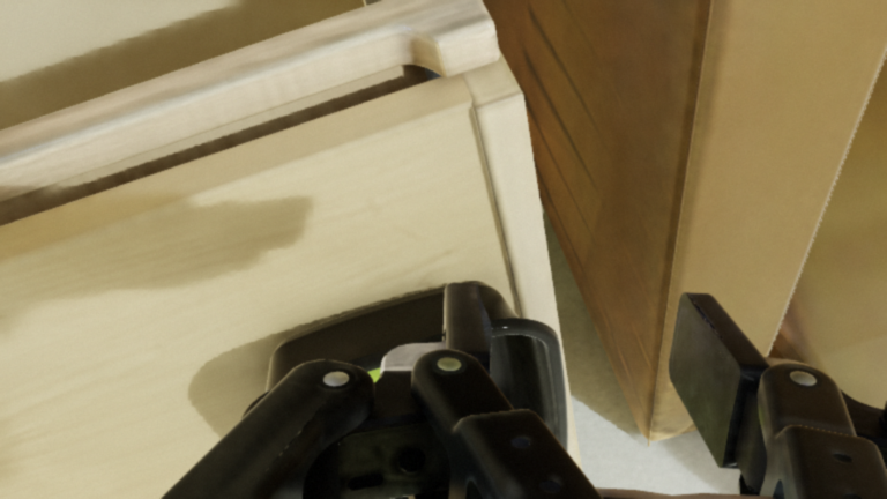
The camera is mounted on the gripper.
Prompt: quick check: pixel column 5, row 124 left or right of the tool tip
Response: I'm going with left.

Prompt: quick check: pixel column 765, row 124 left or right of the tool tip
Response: I'm going with right.

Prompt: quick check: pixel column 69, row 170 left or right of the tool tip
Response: I'm going with left.

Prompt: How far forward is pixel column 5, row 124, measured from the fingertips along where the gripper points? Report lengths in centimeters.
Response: Approximately 27.3 cm.

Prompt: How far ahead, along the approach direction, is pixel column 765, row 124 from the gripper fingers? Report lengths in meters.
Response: Estimated 0.229 m.

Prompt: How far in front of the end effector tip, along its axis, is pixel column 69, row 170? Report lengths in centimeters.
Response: Roughly 12.8 cm ahead of the tips.

